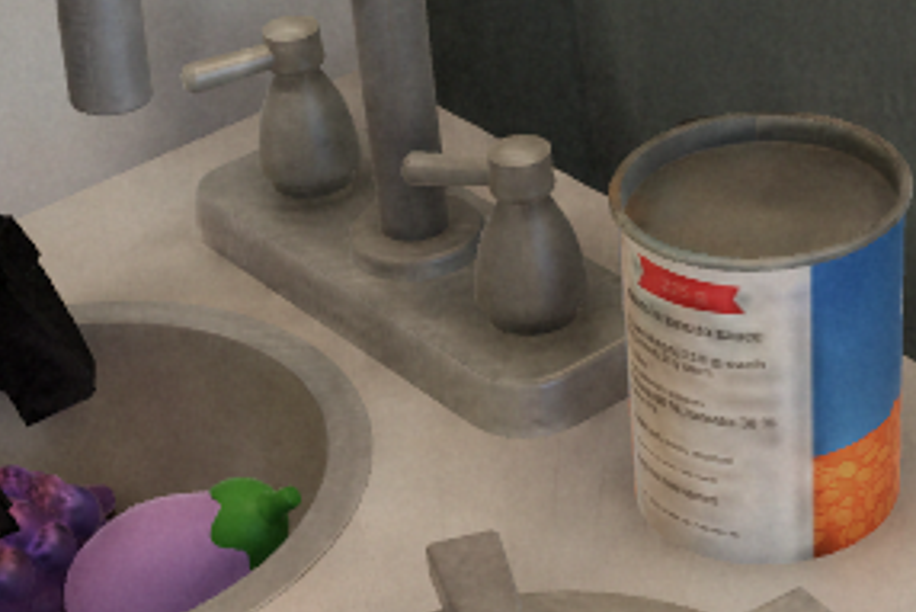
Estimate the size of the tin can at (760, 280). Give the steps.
Physical size ≈ 10.3 cm
Endpoints: (760, 112), (760, 563)
Apparent size = 563 − 112 = 451 px
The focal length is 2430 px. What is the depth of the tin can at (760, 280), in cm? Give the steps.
Distance = focal length × physical size ÷ apparent size = 2430 × 10.3 ÷ 451 = 55.5 cm
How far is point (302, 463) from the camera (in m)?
0.64
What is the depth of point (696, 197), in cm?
54.2
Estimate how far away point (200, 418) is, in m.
0.67
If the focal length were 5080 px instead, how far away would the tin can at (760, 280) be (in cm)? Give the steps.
Distance = focal length × physical size ÷ apparent size = 5080 × 10.3 ÷ 451 = 116.0 cm
